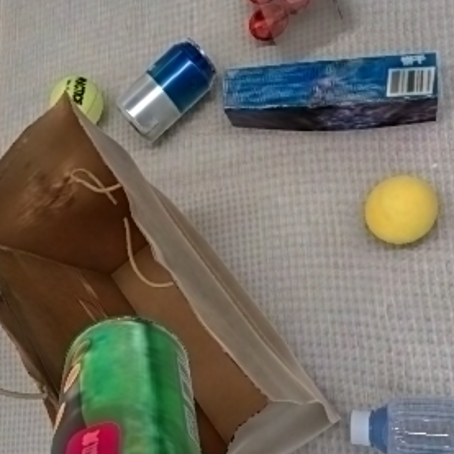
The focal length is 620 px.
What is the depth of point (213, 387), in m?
0.654
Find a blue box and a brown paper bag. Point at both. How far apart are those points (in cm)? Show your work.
Blue box: at (371, 99), depth ≈ 60.1 cm
Brown paper bag: at (64, 245), depth ≈ 62.5 cm
Offset in the image plane ≈ 32.9 cm
Depth offset = 62.5 - 60.1 = 2.4 cm
Total distance = sqrt(offset in the image plane^2 + depth offset^2) = sqrt(32.9^2 + 2.4^2) = 33.0 cm
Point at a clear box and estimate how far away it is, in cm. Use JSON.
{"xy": [305, 13], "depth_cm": 63.1}
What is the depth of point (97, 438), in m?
0.230
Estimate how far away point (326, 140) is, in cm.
66.2
